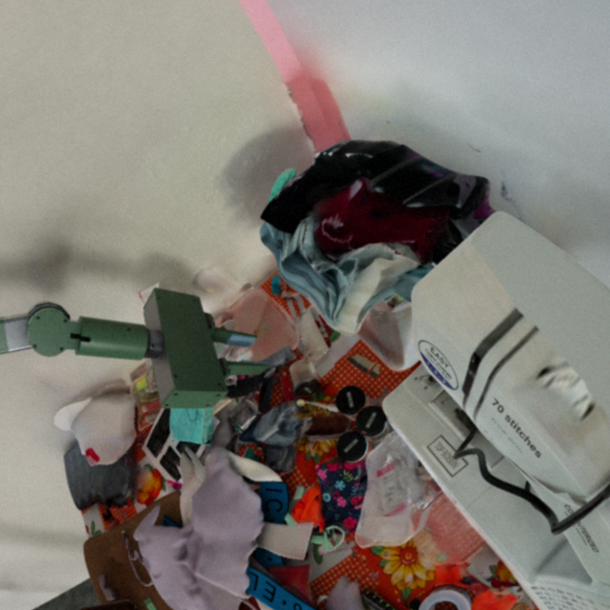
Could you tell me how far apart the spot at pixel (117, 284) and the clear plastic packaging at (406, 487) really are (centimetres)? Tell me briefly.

My estimate is 52.2 cm.

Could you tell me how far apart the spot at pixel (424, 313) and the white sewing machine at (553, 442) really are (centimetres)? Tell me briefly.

My estimate is 11.1 cm.

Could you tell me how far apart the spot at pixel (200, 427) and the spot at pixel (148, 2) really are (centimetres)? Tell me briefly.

My estimate is 61.7 cm.

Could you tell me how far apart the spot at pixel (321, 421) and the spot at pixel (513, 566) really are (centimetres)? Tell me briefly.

My estimate is 32.9 cm.

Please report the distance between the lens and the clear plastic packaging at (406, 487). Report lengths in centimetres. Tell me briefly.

The depth is 38.0 cm.

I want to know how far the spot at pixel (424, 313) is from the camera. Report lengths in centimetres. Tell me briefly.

21.3 cm from the camera.

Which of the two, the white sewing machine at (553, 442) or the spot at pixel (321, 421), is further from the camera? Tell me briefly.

Probably the spot at pixel (321, 421).

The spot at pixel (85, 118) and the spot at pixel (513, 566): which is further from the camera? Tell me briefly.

That would be the spot at pixel (85, 118).

